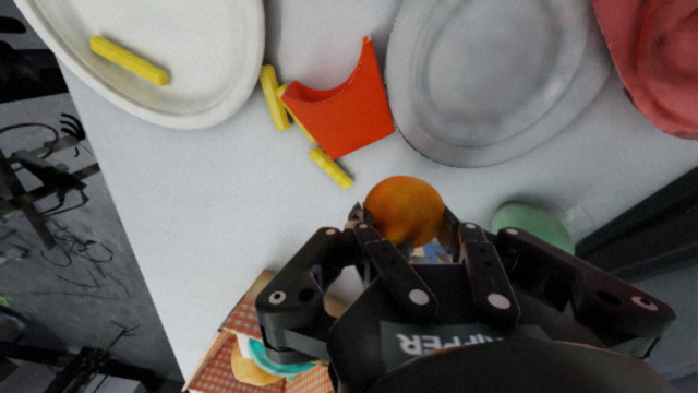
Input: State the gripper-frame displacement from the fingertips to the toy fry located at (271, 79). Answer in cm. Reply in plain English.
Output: Travel 10.5 cm left, 9.6 cm up and 4.3 cm forward.
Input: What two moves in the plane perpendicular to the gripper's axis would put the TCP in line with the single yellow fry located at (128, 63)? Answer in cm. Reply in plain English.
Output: The sideways and vertical offset from the gripper's axis to the single yellow fry located at (128, 63) is 21.9 cm left and 10.8 cm up.
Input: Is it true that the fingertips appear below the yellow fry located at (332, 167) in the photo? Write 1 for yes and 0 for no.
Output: 1.
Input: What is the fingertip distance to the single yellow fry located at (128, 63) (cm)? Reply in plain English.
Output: My estimate: 24.8 cm.
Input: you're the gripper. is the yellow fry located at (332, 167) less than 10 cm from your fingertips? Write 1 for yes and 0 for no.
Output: 1
